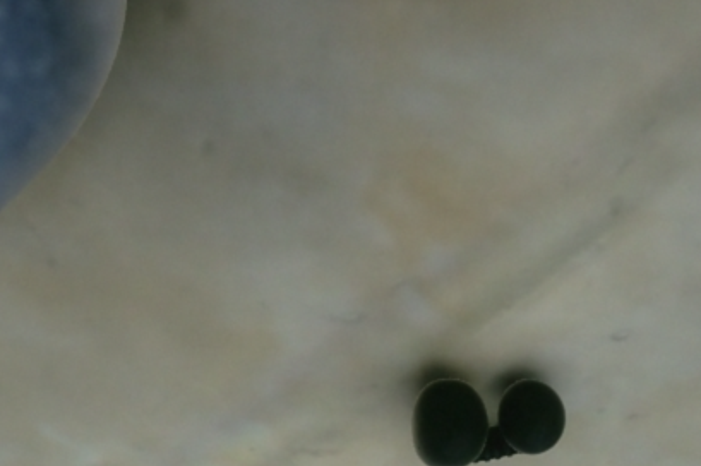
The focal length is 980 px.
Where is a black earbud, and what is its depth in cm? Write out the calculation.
Pixel: (439, 439)
Edge pixels: (411, 424), (565, 424)
Size in pixels = 565 - 411 = 154 px
Actual size ≈ 2.7 cm
Distance = focal length * actual size / size in pixels = 980 * 2.7 / 154 = 17.2 cm
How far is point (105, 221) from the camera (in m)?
0.153
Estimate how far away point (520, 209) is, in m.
0.148
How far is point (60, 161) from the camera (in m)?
0.145
